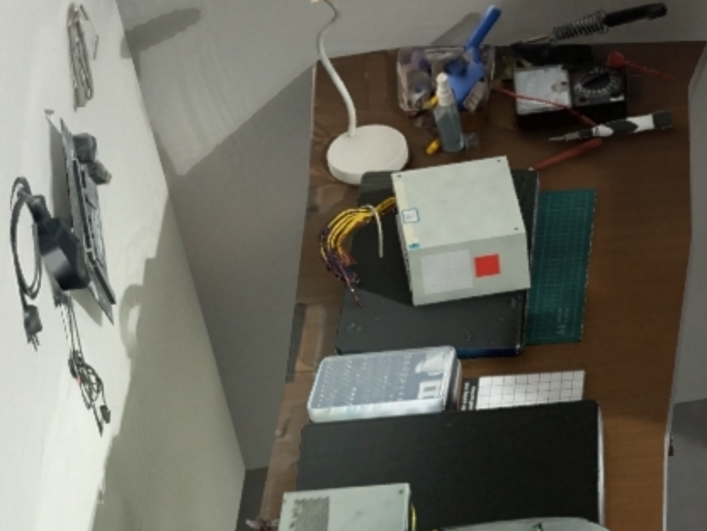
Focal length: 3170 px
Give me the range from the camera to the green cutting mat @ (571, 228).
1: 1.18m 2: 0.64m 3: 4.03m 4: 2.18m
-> 3
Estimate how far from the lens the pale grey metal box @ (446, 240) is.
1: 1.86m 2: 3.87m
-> 2
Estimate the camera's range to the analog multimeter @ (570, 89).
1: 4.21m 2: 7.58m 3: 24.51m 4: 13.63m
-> 1
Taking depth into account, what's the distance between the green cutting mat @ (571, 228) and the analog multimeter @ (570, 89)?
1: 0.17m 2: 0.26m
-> 2
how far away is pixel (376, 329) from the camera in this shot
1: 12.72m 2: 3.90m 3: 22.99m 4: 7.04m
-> 2
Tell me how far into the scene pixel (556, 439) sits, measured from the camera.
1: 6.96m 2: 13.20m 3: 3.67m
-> 3
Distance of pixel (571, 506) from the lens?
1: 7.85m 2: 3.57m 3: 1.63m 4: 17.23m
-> 2
